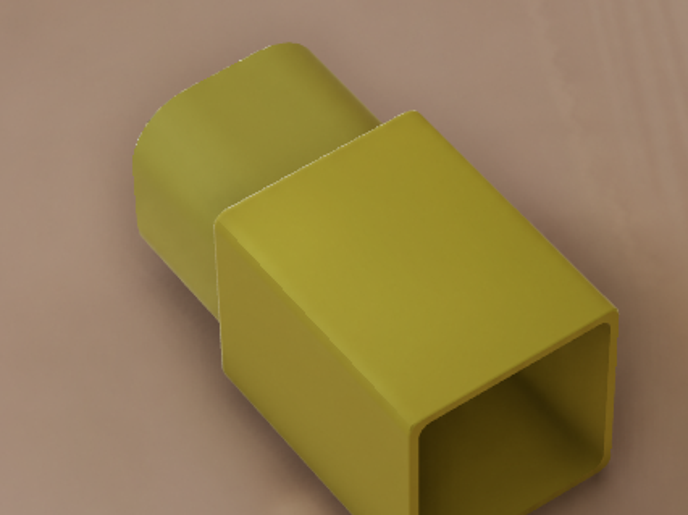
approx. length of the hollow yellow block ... 7 centimeters
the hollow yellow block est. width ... 4 centimeters
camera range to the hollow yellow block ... 47 centimeters
